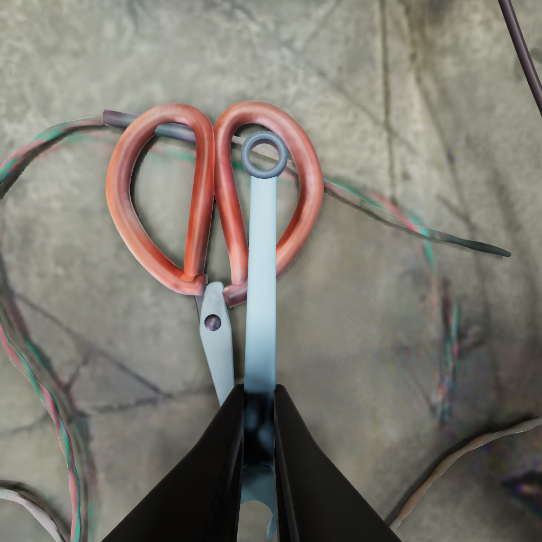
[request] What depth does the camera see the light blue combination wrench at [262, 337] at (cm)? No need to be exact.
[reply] 9
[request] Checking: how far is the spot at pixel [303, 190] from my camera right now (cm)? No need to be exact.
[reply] 16
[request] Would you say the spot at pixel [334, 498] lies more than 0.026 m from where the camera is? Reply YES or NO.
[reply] YES
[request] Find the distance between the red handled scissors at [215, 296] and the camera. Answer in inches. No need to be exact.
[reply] 7
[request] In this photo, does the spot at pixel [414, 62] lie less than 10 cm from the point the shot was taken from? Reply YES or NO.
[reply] NO
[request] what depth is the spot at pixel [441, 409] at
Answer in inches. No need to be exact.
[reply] 8
